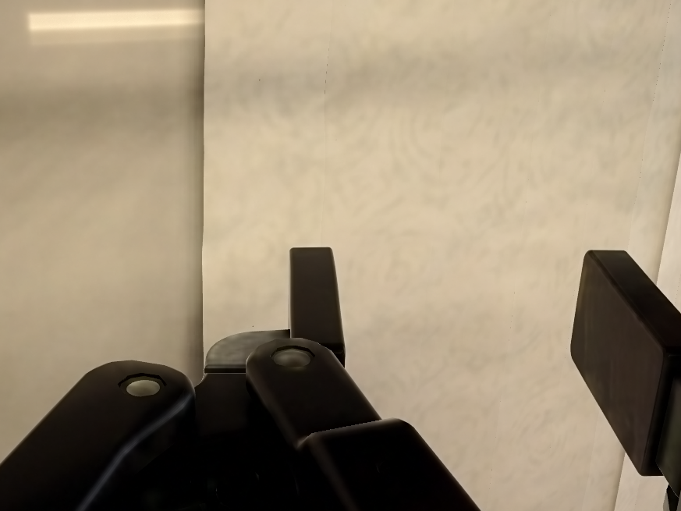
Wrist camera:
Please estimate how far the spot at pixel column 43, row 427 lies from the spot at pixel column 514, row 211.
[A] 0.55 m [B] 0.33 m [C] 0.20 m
[C] 0.20 m
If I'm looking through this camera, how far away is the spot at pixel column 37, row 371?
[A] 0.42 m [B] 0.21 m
[B] 0.21 m
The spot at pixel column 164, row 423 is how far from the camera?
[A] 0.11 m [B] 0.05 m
[A] 0.11 m
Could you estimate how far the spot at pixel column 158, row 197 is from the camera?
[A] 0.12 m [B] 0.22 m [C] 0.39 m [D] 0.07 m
[B] 0.22 m
